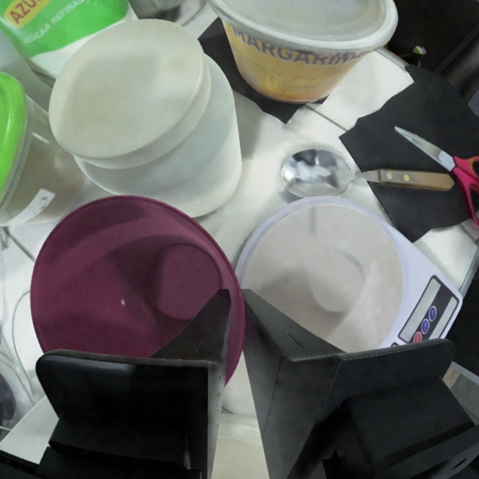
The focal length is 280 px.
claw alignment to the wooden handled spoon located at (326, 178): Right by 96 millimetres / up by 38 millimetres
